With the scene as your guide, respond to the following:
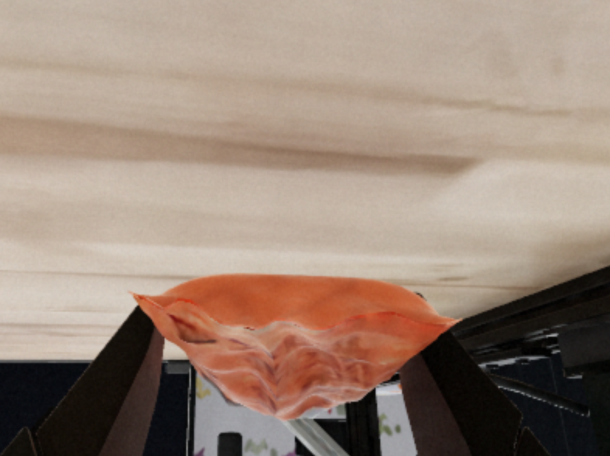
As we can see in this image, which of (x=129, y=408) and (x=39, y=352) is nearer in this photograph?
(x=129, y=408)

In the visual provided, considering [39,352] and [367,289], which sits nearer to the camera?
[367,289]

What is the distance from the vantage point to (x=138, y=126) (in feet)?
0.428

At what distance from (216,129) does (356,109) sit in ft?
0.109

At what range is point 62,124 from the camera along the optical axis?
128 mm

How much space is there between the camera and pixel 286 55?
107 mm

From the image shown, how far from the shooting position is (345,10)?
0.096 metres

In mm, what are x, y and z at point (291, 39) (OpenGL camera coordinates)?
(-3, 35, -102)

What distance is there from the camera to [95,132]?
132 mm

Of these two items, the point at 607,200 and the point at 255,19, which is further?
the point at 607,200

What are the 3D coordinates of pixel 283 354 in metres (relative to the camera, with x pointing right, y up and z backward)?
(-0.003, -0.019, -0.087)

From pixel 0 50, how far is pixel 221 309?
64mm

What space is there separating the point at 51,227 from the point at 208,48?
0.118 m

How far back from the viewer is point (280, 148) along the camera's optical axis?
14.4 cm

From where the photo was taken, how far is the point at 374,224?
203mm

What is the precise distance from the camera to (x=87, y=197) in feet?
0.558

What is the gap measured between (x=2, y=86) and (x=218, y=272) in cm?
15.6

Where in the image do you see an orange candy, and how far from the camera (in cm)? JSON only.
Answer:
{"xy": [275, 360], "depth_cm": 8.7}
